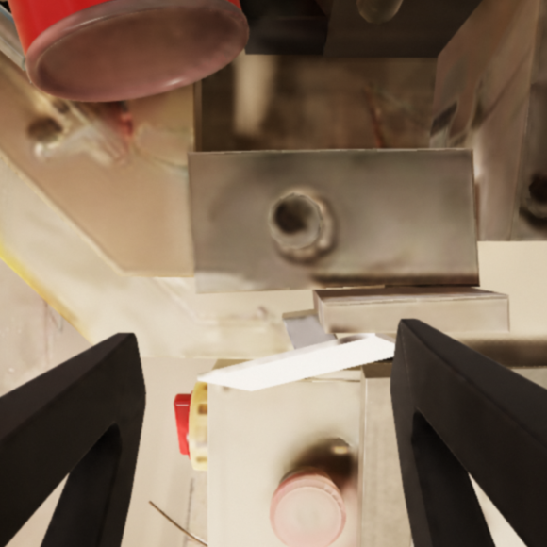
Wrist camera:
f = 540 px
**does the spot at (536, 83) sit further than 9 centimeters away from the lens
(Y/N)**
Y

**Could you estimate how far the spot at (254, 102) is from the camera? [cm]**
24.2 centimeters

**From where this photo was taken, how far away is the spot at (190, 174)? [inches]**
6.2 inches

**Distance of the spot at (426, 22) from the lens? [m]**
0.201 meters

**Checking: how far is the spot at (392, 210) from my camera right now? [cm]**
15.7 centimeters

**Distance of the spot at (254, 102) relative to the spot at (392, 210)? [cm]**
11.1 centimeters

